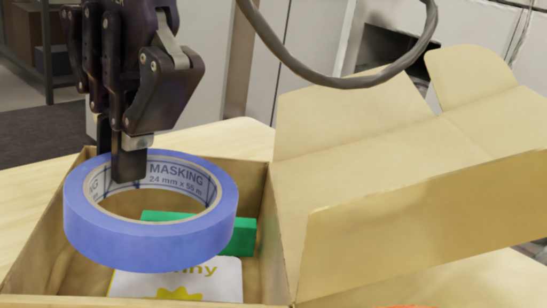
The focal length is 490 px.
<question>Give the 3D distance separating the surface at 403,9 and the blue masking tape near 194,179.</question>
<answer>83.2 centimetres</answer>
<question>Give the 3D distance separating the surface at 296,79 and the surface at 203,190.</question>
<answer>104.0 centimetres</answer>
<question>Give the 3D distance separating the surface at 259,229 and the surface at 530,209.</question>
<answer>22.1 centimetres</answer>
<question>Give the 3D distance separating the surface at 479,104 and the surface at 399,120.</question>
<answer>6.3 centimetres</answer>
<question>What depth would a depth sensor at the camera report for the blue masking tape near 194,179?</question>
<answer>33.0 centimetres</answer>
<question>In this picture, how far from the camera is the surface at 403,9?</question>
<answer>102.6 centimetres</answer>
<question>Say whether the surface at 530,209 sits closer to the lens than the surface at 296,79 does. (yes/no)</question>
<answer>Yes</answer>
